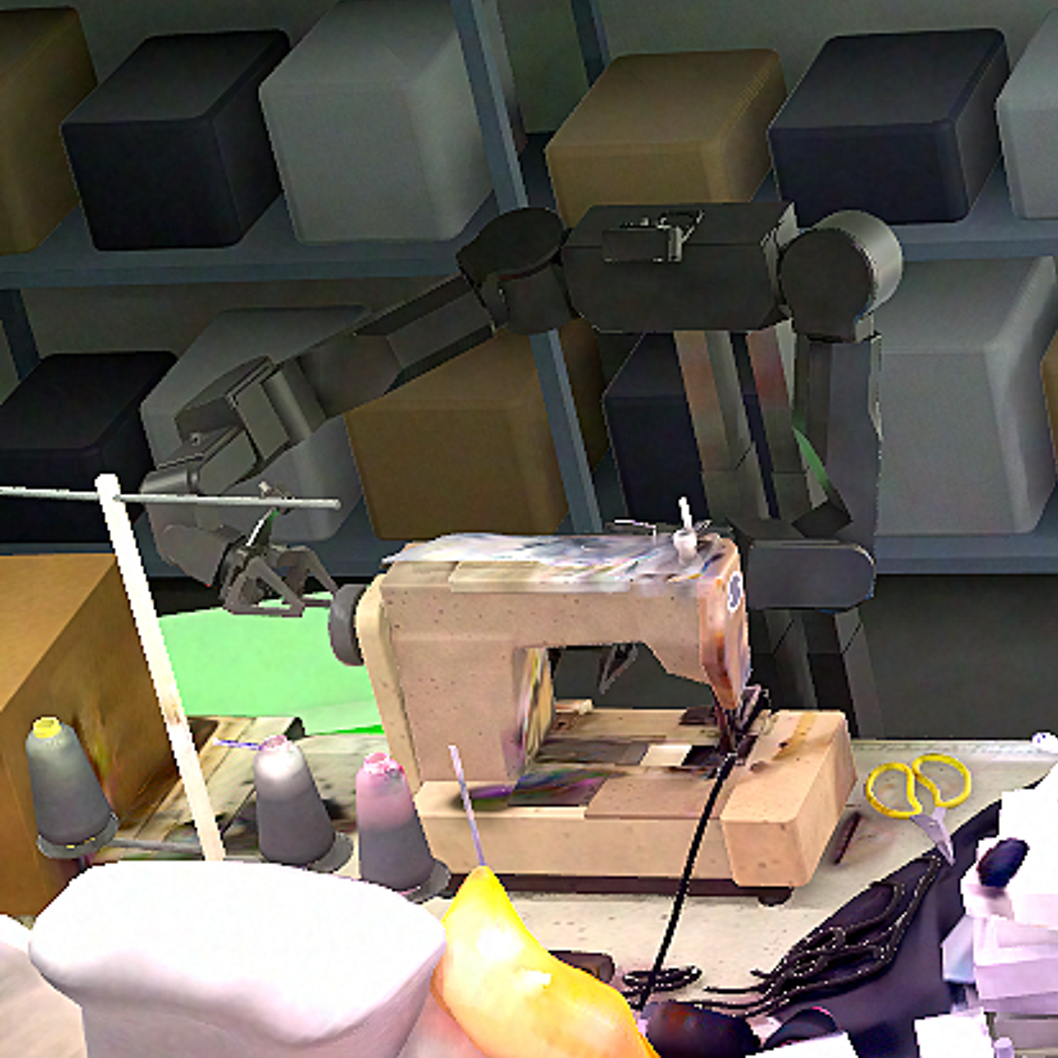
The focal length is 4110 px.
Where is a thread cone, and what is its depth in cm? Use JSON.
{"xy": [406, 849], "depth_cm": 433.4}
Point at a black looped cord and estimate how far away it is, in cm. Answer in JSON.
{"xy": [787, 972], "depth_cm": 434.1}
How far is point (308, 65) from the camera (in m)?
6.358
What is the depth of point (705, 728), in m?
4.590
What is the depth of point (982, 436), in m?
6.251
